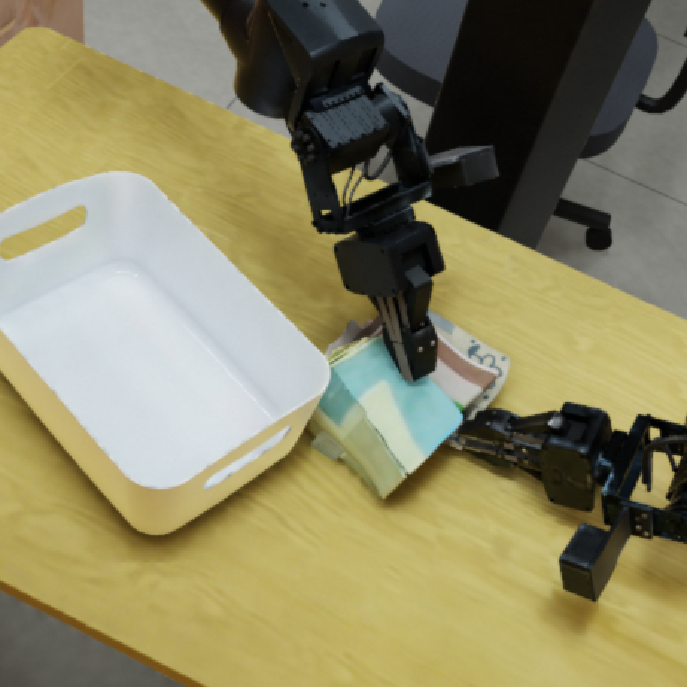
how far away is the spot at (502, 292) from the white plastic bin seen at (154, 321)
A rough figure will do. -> About 0.4 m.
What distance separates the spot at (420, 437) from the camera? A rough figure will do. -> About 0.9 m.
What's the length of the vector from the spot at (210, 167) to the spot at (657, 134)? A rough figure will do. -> About 1.7 m.
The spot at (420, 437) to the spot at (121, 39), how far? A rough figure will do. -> About 1.8 m.
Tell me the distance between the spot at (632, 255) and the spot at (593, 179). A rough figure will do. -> About 0.2 m.
